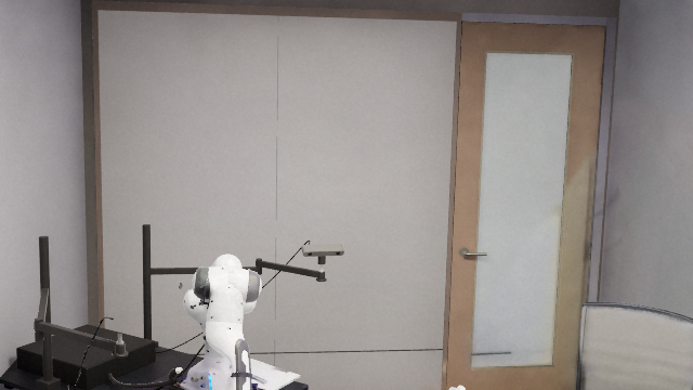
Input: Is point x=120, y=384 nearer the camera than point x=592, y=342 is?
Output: Yep
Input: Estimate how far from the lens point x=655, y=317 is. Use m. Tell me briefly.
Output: Approximately 3.43 m.
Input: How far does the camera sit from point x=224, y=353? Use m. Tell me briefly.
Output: 2.39 m or so.
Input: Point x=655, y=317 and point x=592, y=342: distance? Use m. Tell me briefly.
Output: Best guess: 0.28 m.
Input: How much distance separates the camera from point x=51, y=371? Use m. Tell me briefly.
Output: Roughly 2.99 m.
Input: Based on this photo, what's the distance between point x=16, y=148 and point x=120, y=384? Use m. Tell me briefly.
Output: About 1.06 m apart.
